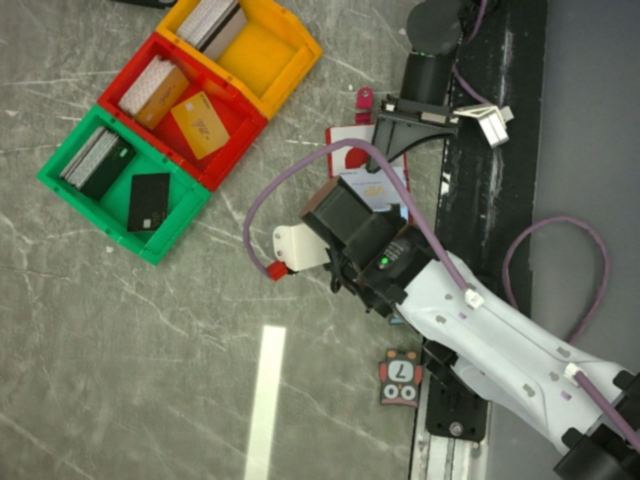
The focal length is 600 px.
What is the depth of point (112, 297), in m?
0.81
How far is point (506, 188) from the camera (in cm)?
78.5
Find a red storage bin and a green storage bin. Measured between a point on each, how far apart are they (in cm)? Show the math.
Red storage bin: pixel (233, 105), depth: about 80.1 cm
Green storage bin: pixel (189, 206), depth: about 78.1 cm
Gap across the image: about 14.6 cm
Depth gap = 80.1 - 78.1 = 2.0 cm
Total distance = sqrt(gap across the image^2 + depth gap^2) = sqrt(14.6^2 + 2.0^2) = 14.7 cm
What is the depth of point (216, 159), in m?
0.78
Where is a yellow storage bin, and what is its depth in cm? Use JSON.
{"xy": [274, 40], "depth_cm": 84.6}
